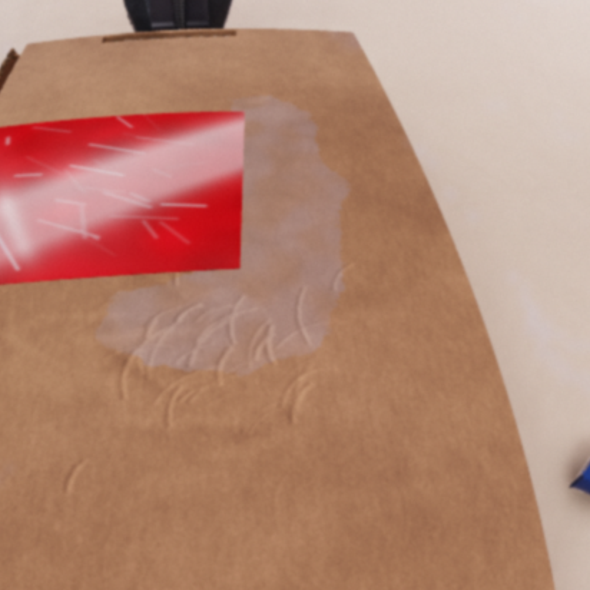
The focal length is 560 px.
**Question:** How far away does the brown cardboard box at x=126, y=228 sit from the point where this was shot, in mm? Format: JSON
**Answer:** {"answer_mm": 90}

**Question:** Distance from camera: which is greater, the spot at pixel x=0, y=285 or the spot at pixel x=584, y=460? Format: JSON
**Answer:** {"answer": "spot at pixel x=584, y=460"}

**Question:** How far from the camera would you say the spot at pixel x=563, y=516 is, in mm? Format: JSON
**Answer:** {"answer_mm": 124}

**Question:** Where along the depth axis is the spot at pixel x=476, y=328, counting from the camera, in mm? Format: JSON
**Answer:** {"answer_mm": 84}

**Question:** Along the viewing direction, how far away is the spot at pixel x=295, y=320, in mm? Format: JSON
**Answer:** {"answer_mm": 81}

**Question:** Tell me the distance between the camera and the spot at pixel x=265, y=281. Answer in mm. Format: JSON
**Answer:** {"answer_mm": 86}

